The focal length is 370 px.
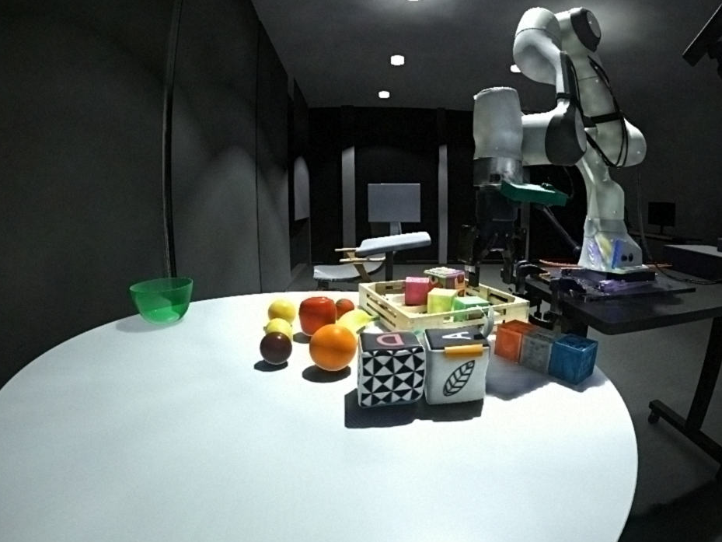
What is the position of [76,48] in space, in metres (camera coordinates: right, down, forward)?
(-0.772, -0.602, 0.658)

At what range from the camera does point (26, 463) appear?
0.778ft

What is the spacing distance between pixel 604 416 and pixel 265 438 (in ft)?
1.327

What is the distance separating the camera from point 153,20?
1014mm

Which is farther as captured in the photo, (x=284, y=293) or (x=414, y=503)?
(x=284, y=293)

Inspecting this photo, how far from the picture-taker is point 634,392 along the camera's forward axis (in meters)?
1.615

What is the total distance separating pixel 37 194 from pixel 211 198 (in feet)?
3.827

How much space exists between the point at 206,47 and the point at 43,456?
1.864 metres

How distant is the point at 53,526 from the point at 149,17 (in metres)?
1.507

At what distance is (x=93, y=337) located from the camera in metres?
0.614

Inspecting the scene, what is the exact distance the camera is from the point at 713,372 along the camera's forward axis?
3.138 feet

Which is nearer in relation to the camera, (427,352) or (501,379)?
(427,352)

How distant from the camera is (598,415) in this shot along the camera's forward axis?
36.8 cm

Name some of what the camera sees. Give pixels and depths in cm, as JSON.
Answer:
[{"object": "dark purple fruit", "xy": [277, 345], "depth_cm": 54.1}, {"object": "orange block", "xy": [504, 332], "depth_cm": 56.5}, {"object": "black white cube", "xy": [387, 382], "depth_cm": 41.2}, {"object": "blue block", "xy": [573, 354], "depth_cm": 45.5}]

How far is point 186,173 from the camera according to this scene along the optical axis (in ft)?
4.662

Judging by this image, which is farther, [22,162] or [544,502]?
[22,162]

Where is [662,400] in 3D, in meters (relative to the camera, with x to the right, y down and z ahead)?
(1.657, 0.722, 1.463)

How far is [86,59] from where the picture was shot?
2.340ft
